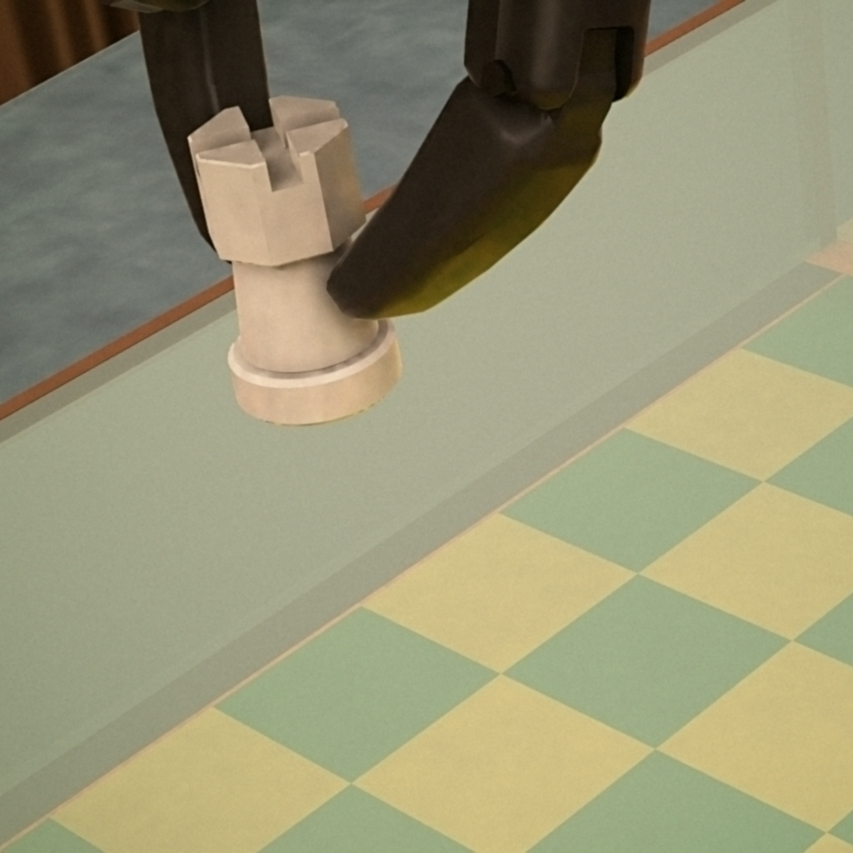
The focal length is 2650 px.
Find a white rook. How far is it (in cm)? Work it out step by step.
Location: (298, 371)
Endpoints: (263, 128), (328, 422)
Size in pixels = √((328 − 263)² + (422 − 128)²) = 301 px
Physical size ≈ 3.8 cm
Depth = focal length × physical size / size in pixels = 2650 × 3.8 / 301 = 33.5 cm
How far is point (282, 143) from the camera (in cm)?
33.4
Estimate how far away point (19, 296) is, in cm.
67.7
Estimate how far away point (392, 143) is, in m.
0.727
